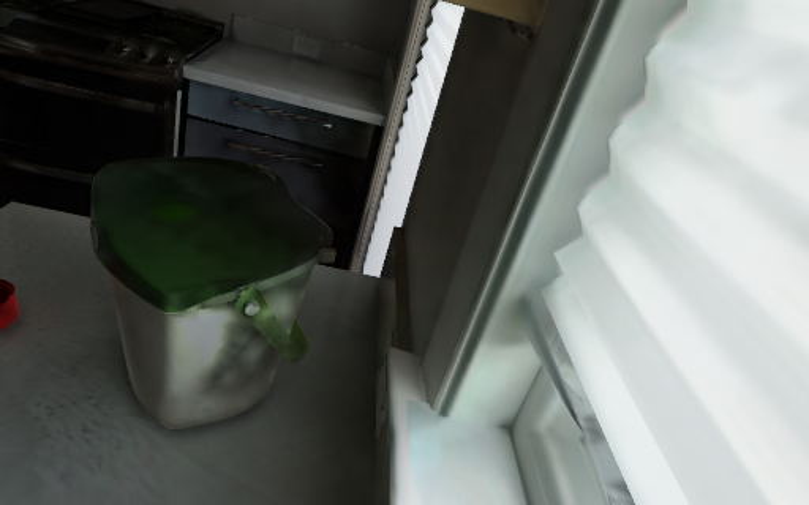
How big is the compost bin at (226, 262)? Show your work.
Physical span ≈ 30.7 cm
Edges: (189, 156), (257, 400)
Apparent span = sqrt((257 - 189)^2 + (400 - 156)^2) = 253 px
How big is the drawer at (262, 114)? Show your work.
Physical span ≈ 65.4 cm
Edges: (188, 96), (371, 141)
Apparent span = sqrt((371 - 188)^2 + (141 - 96)^2) = 188 px
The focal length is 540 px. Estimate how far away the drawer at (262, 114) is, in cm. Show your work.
Depth = focal length * physical span / apparent span = 540 * 65.4 / 188 = 187.9 cm
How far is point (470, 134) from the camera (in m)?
0.598
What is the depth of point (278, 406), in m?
0.671
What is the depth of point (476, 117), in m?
0.586
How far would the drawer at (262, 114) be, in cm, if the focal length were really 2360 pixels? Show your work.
Depth = focal length * physical span / apparent span = 2360 * 65.4 / 188 = 821.0 cm
